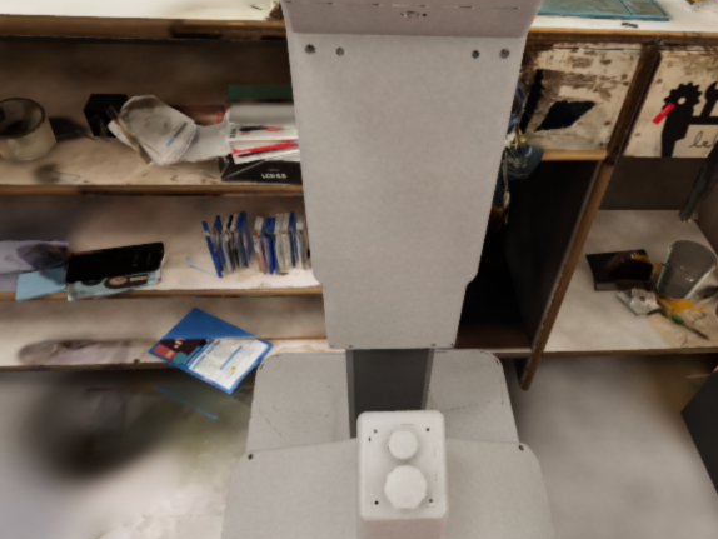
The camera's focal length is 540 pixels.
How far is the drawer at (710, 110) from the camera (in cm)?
85.6
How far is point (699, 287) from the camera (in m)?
1.419
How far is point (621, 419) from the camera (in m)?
1.322
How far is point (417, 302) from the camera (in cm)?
63.1
